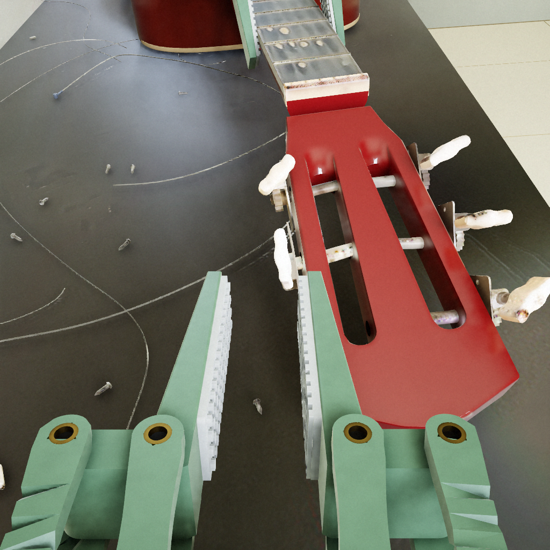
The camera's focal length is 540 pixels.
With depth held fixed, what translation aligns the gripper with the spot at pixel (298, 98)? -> Right by 17 millimeters / up by 37 millimeters
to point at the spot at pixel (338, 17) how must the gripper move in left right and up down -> Right by 47 millimeters / up by 69 millimeters
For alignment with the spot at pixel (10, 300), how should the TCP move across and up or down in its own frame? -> Left by 157 millimeters / down by 75 millimeters
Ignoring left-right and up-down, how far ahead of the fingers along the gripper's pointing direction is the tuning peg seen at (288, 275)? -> Approximately 37 millimeters
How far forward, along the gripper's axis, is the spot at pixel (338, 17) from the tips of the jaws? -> Approximately 253 millimeters
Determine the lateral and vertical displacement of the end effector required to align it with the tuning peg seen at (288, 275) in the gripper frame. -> Right by 9 millimeters / down by 10 millimeters
